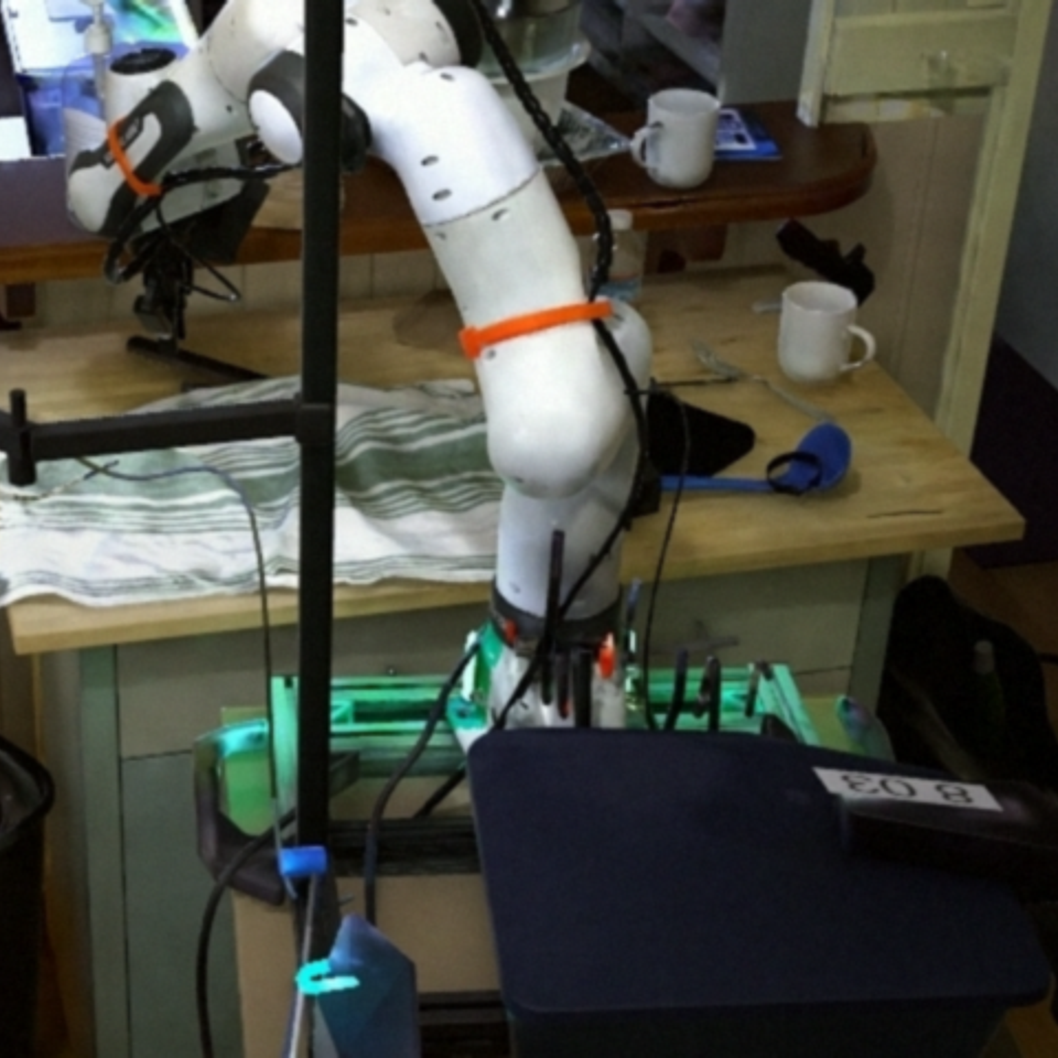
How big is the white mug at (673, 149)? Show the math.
Physical size ~ 12.3 cm
Edge pixels: (669, 187), (680, 88)
Size in pixels = sqrt((680 - 669)**2 + (187 - 88)**2) = 100 px
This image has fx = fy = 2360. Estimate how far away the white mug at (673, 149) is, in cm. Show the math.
Depth = focal length * physical size / size in pixels = 2360 * 12.3 / 100 = 290.3 cm
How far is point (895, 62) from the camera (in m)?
2.945
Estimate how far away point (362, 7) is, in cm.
196.5
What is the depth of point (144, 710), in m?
2.370
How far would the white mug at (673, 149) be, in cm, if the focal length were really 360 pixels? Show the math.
Depth = focal length * physical size / size in pixels = 360 * 12.3 / 100 = 44.3 cm
